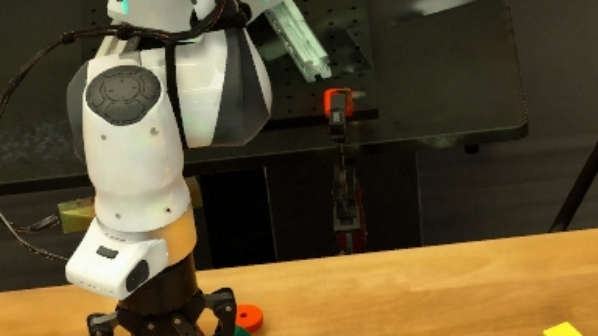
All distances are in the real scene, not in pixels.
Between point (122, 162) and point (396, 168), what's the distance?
It's about 158 centimeters.

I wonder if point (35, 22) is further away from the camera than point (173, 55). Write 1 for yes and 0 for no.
1

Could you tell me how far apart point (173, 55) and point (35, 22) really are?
Close to 63 centimeters.

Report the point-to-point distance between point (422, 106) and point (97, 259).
56 centimeters

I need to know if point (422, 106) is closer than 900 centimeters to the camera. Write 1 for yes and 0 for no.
1

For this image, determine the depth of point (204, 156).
Around 388 centimeters.

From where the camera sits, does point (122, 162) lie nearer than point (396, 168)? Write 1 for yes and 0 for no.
1

